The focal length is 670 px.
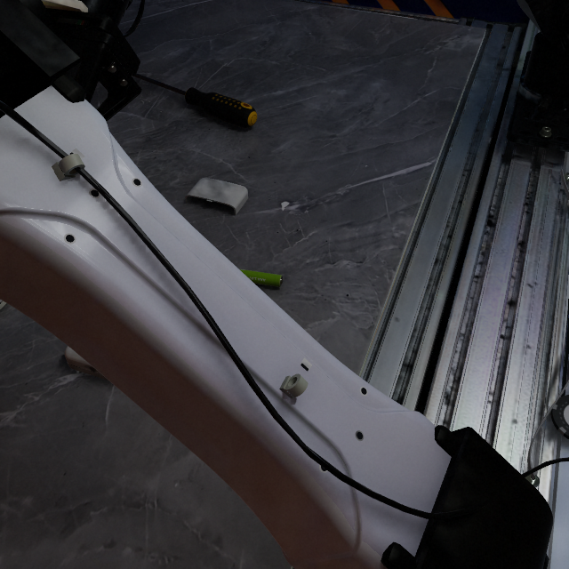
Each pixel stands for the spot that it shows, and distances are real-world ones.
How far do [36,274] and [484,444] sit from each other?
173 mm

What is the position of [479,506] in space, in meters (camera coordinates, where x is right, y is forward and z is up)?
(0.069, 0.237, -0.079)

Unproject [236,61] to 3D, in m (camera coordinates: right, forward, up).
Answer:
(-0.060, 0.846, 0.283)

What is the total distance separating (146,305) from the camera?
208 millimetres

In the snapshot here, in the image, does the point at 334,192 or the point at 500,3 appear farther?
the point at 500,3

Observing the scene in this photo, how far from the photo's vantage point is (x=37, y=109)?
0.21 metres

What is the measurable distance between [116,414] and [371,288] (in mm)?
227

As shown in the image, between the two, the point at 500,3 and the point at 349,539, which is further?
the point at 500,3

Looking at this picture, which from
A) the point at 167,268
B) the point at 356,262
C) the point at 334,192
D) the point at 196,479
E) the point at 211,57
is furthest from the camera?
the point at 211,57

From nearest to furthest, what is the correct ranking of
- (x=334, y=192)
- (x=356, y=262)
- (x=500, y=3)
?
(x=356, y=262), (x=334, y=192), (x=500, y=3)

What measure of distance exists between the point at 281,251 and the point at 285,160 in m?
0.14

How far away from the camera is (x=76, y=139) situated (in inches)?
8.50

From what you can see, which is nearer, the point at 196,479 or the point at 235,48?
the point at 196,479

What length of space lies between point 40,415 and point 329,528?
30.5 centimetres

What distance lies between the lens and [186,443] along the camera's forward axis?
0.792 ft

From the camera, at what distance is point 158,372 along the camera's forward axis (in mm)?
217

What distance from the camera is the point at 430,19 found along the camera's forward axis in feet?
3.35

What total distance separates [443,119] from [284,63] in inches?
8.86

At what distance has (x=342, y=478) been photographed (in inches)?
8.32

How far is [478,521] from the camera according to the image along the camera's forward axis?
23.6 centimetres

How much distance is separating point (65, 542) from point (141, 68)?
1.998ft

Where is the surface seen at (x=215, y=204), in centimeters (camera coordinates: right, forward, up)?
(-6.6, 63.4, 7.7)

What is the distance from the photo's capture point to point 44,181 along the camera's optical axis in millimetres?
204
